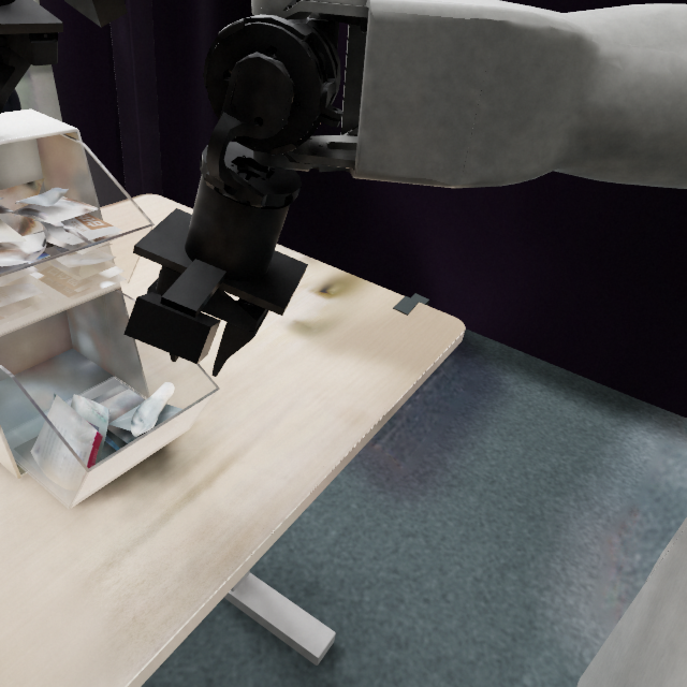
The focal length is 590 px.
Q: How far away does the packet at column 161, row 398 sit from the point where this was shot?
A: 502 mm.
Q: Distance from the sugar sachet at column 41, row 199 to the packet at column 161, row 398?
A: 188 mm.
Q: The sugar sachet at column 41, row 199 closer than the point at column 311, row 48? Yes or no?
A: No.
